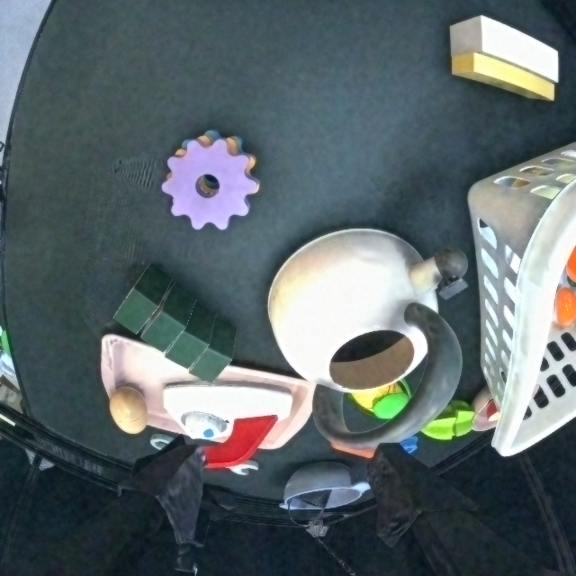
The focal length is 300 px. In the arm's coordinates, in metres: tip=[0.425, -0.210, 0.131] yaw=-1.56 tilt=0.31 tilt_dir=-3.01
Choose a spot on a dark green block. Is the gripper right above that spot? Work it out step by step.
Dark green block: at (163, 319)
Spot straight below the gripper: (278, 248)
Offset right in the image ≈ -0.078 m
Offset up in the image ≈ -0.030 m
Image right, in the arm's axes = (cos(yaw), sin(yaw)) = (cos(-1.56), sin(-1.56)) = (0.011, -1.000)
Image up, in the arm's axes = (-sin(yaw), cos(yaw)) = (1.000, 0.011)
Move = offset right × image right + offset up × image up = -0.078 × (0.011, -1.000) + (-0.030) × (1.000, 0.011) = (-0.031, 0.078) m
Target = tip + move = (0.425, -0.210) + (-0.031, 0.078) = (0.394, -0.132) m
Distance to move = √((-0.031)² + 0.078²) = 0.084 m
Lined up (within 0.02 m)? 0.084 ≥ 0.02, so no
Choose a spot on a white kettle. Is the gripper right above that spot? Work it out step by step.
White kettle: at (339, 289)
Spot straight below the gripper: (278, 248)
Offset right in the image ≈ 0.032 m
Offset up in the image ≈ 0.002 m
Image right, in the arm's axes = (cos(yaw), sin(yaw)) = (cos(-1.56), sin(-1.56)) = (0.011, -1.000)
Image up, in the arm's axes = (-sin(yaw), cos(yaw)) = (1.000, 0.011)
Move = offset right × image right + offset up × image up = 0.032 × (0.011, -1.000) + 0.002 × (1.000, 0.011) = (0.002, -0.032) m
Target = tip + move = (0.425, -0.210) + (0.002, -0.032) = (0.427, -0.242) m
Distance to move = √(0.002² + (-0.032)²) = 0.032 m
Lined up (within 0.02 m)? 0.032 ≥ 0.02, so no
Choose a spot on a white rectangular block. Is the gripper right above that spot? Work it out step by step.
White rectangular block: at (504, 36)
Spot straight below the gripper: (278, 248)
Offset right in the image ≈ 0.127 m
Offset up in the image ≈ 0.157 m
Image right, in the arm's axes = (cos(yaw), sin(yaw)) = (cos(-1.56), sin(-1.56)) = (0.011, -1.000)
Image up, in the arm's axes = (-sin(yaw), cos(yaw)) = (1.000, 0.011)
Move = offset right × image right + offset up × image up = 0.127 × (0.011, -1.000) + 0.157 × (1.000, 0.011) = (0.158, -0.125) m
Target = tip + move = (0.425, -0.210) + (0.158, -0.125) = (0.583, -0.335) m
Distance to move = √(0.158² + (-0.125)²) = 0.201 m
Lined up (within 0.02 m)? 0.201 ≥ 0.02, so no
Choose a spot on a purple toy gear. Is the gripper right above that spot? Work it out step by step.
Purple toy gear: at (183, 171)
Spot straight below the gripper: (278, 248)
Offset right in the image ≈ -0.050 m
Offset up in the image ≈ 0.063 m
Image right, in the arm's axes = (cos(yaw), sin(yaw)) = (cos(-1.56), sin(-1.56)) = (0.011, -1.000)
Image up, in the arm's axes = (-sin(yaw), cos(yaw)) = (1.000, 0.011)
Move = offset right × image right + offset up × image up = -0.050 × (0.011, -1.000) + 0.063 × (1.000, 0.011) = (0.062, 0.051) m
Target = tip + move = (0.425, -0.210) + (0.062, 0.051) = (0.487, -0.159) m
Distance to move = √(0.062² + 0.051²) = 0.080 m
Lined up (within 0.02 m)? 0.080 ≥ 0.02, so no
